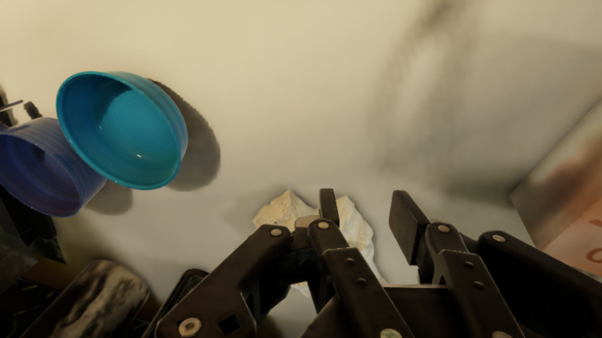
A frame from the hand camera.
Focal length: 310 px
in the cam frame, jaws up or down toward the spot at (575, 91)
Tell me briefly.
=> Move up in the image.
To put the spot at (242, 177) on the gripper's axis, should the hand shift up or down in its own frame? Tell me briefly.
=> Move down.
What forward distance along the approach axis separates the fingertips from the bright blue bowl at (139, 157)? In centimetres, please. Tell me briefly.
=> Around 16.4 cm to go.
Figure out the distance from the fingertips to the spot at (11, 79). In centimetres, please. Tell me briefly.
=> It measures 38.1 cm.
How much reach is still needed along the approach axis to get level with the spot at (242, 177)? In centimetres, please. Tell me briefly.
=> Approximately 15.6 cm.
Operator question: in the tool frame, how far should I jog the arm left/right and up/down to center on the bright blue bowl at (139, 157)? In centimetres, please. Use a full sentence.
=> Move the gripper 20.2 cm to the left and 2.6 cm down.
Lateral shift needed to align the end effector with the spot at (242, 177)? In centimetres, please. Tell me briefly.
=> For the spot at (242, 177): 9.3 cm to the left.
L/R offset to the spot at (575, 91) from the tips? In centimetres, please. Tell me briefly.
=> Approximately 16.3 cm to the right.
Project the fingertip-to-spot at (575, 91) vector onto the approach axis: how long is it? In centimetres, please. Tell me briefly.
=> Looks like 7.3 cm.
